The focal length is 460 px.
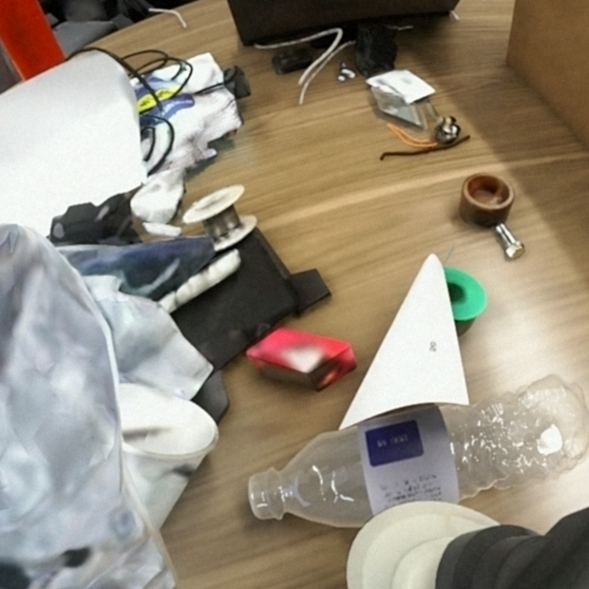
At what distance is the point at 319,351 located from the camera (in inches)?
12.20

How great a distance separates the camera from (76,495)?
0.439 ft

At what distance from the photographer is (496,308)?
0.336m

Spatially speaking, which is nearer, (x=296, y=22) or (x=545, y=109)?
(x=545, y=109)

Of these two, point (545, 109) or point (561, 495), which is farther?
point (545, 109)

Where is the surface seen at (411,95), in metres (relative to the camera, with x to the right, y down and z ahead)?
(0.119, -0.229, 0.482)

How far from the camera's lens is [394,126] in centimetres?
46.6

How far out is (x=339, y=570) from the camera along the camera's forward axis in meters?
0.259

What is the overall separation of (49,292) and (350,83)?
47.2 centimetres

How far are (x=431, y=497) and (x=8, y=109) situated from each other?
54.6 centimetres

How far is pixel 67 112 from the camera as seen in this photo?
1.452ft

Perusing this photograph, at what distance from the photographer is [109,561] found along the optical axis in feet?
0.553

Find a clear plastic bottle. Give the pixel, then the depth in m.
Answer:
(395, 452), 0.236 m

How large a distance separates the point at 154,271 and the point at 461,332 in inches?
8.55

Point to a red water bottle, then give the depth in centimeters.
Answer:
[23, 47], 58.9 centimeters

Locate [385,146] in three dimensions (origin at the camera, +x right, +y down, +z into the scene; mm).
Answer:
(85, -153, 453)

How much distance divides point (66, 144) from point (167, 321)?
1.059 feet

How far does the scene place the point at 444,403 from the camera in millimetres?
304

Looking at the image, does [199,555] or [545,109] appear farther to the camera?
[545,109]
